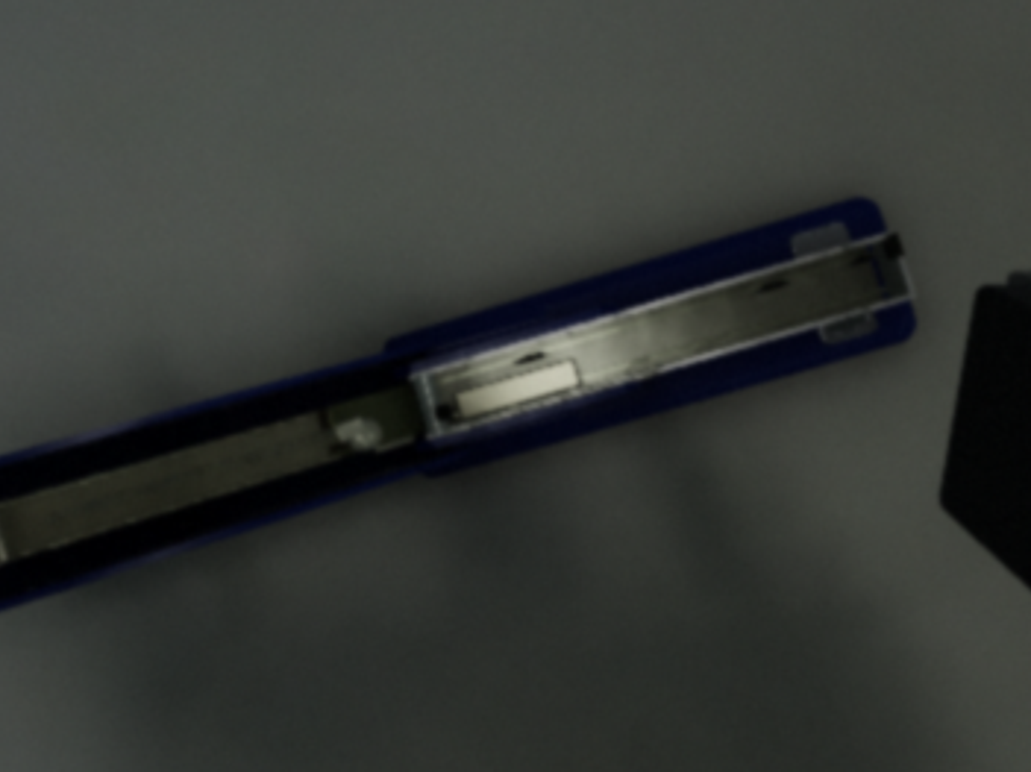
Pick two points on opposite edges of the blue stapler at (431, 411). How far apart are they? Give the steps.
Real span ≈ 3.6 cm
Edges: (408, 332), (450, 474)
Span in the image = √((450 - 408)² + (474 - 332)²) = 148 px
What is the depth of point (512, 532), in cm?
25.5
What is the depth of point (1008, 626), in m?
0.24
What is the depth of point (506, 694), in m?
0.25
